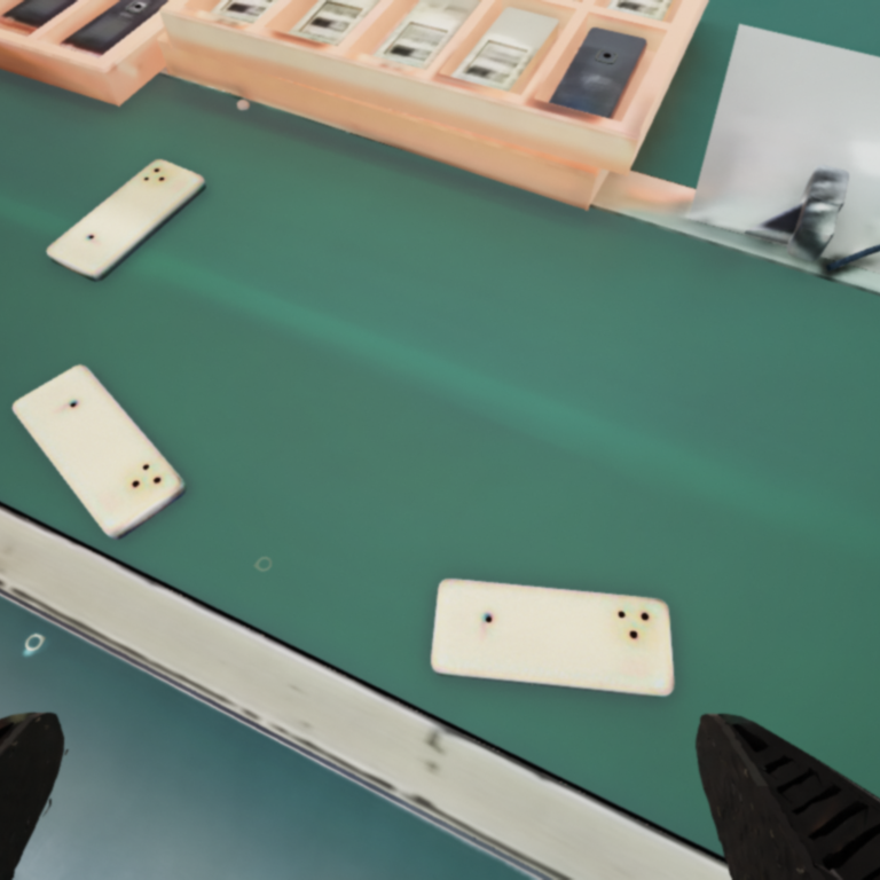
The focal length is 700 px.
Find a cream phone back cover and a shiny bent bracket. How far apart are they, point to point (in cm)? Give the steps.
Cream phone back cover: at (590, 629), depth ≈ 36.0 cm
Shiny bent bracket: at (817, 204), depth ≈ 50.6 cm
Gap across the image ≈ 33.1 cm
Depth gap = 50.6 − 36.0 = 14.6 cm
Distance = √(gap across the image² + depth gap²) = √(33.1² + 14.6²) = 36.2 cm
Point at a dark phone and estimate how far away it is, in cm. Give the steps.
Location: (599, 63)
Edge pixels: (572, 58), (628, 86)
Size in pixels = √((628 − 572)² + (86 − 58)²) = 63 px
True size ≈ 5.0 cm
Distance = focal length × true size ÷ size in pixels = 700 × 5.0 ÷ 63 = 55.6 cm
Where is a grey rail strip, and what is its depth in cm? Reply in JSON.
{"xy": [143, 614], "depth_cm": 36.8}
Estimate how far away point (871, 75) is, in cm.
64.0
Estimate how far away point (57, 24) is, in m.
0.609
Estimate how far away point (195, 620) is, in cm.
36.7
